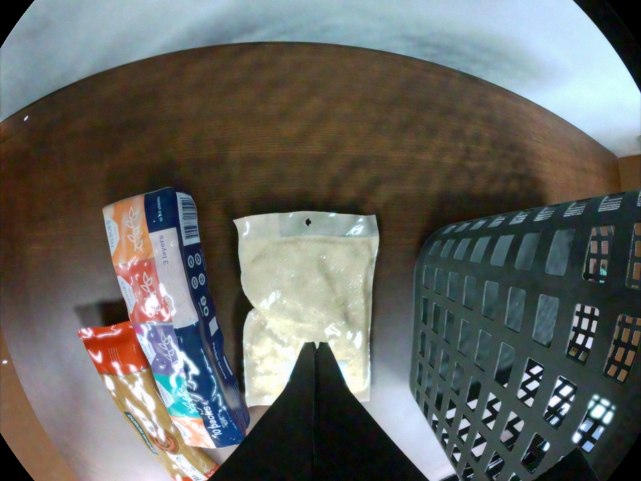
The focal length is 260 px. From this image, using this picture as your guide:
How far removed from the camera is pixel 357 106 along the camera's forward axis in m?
0.255

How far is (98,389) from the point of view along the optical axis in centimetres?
21.5

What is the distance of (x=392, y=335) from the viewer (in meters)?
0.275

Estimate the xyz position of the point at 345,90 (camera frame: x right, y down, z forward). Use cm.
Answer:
(2.8, -16.6, 25.2)

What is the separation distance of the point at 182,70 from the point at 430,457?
2.209 feet

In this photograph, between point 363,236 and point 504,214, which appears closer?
point 504,214

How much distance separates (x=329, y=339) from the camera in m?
0.242

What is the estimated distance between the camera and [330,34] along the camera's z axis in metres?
0.228

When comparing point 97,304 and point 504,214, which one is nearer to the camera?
point 504,214

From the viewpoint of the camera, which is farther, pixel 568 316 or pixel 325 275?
pixel 325 275

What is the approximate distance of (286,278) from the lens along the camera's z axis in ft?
0.752

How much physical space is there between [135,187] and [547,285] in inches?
13.33

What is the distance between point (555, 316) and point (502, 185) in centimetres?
26.0

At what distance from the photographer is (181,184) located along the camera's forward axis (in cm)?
23.0

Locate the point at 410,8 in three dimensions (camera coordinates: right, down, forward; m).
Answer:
(0.092, -0.236, 0.175)

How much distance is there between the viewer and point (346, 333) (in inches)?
9.39

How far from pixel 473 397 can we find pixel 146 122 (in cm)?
52.0
